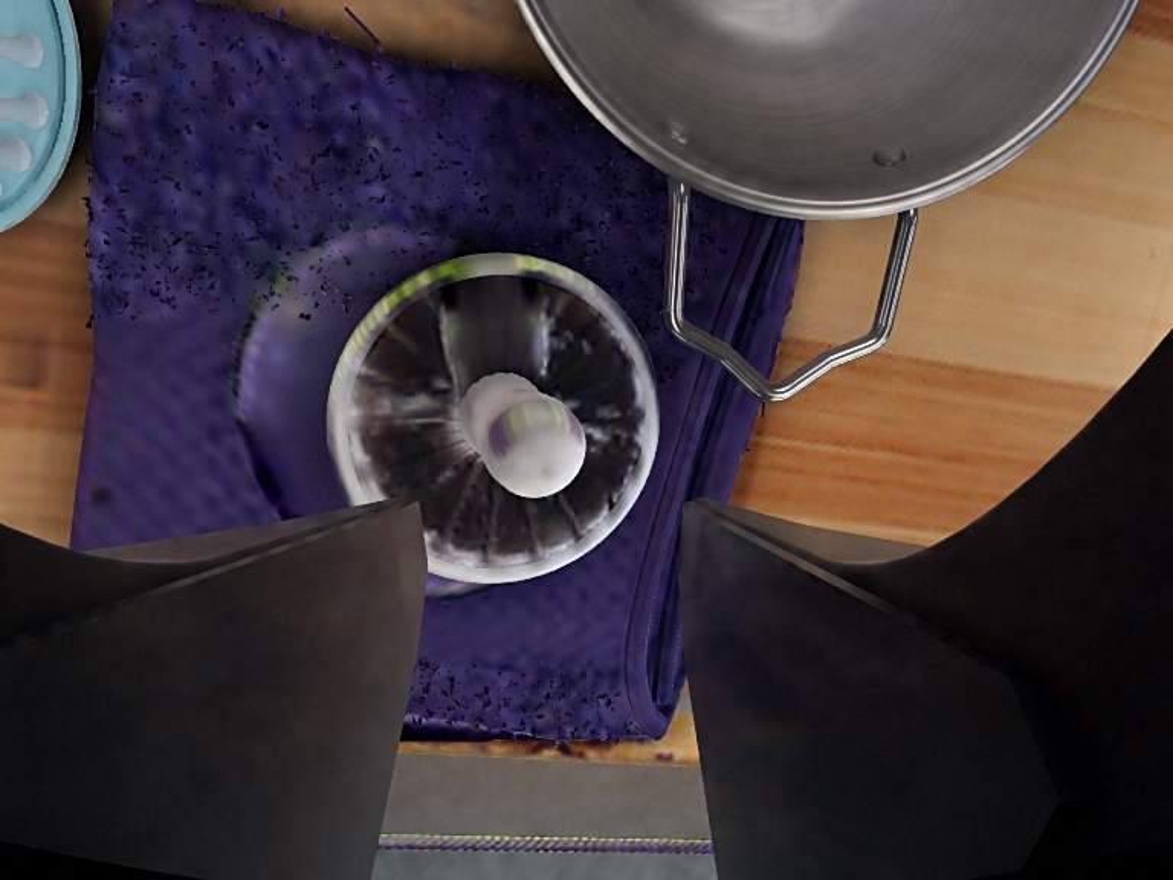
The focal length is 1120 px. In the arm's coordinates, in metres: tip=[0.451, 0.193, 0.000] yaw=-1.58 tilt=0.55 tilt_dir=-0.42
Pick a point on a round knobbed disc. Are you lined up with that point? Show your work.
Round knobbed disc: at (491, 396)
Spot straight below the gripper: (529, 495)
Gap right in the image ≈ -0.003 m
Gap up in the image ≈ 0.010 m
Image right, in the arm's axes = (cos(yaw), sin(yaw)) = (cos(-1.58), sin(-1.58)) = (-0.009, -1.000)
Image up, in the arm's axes = (-sin(yaw), cos(yaw)) = (1.000, -0.009)
Move = gap right × image right + gap up × image up = -0.003 × (-0.009, -1.000) + 0.010 × (1.000, -0.009) = (0.010, 0.003) m
Target = tip + move = (0.451, 0.193) + (0.010, 0.003) = (0.461, 0.196) m
Length of the move = √(0.010² + 0.003²) = 0.010 m
Lined up (within 0.02 m)? 0.010 < 0.02, so yes
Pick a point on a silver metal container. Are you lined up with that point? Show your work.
Silver metal container: at (668, 75)
Spot straight below the gripper: (529, 495)
Gap right in the image ≈ 0.028 m
Gap up in the image ≈ 0.052 m
Image right, in the arm's axes = (cos(yaw), sin(yaw)) = (cos(-1.58), sin(-1.58)) = (-0.009, -1.000)
Image up, in the arm's axes = (-sin(yaw), cos(yaw)) = (1.000, -0.009)
Move = gap right × image right + gap up × image up = 0.028 × (-0.009, -1.000) + 0.052 × (1.000, -0.009) = (0.052, -0.028) m
Target = tip + move = (0.451, 0.193) + (0.052, -0.028) = (0.503, 0.165) m
Length of the move = √(0.052² + (-0.028)²) = 0.059 m
Lined up (within 0.02 m)? 0.059 ≥ 0.02, so no
